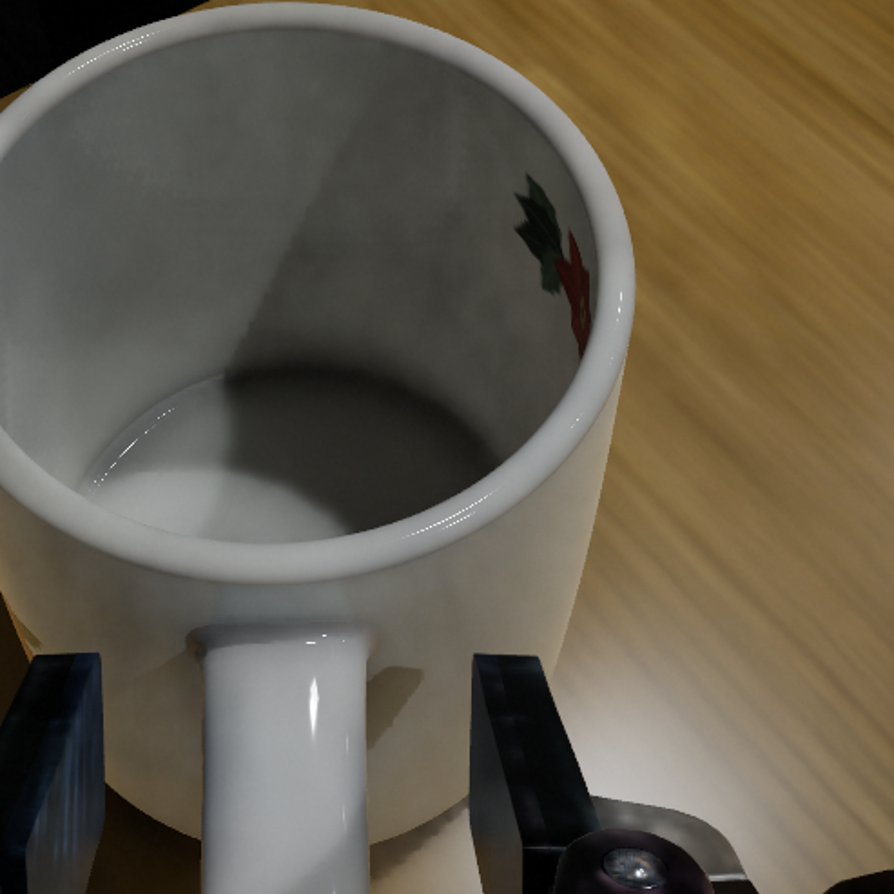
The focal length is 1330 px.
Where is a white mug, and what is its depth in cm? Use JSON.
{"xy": [356, 448], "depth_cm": 25.9}
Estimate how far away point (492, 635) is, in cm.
16.9
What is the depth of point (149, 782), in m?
0.202
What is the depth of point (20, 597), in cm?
17.4
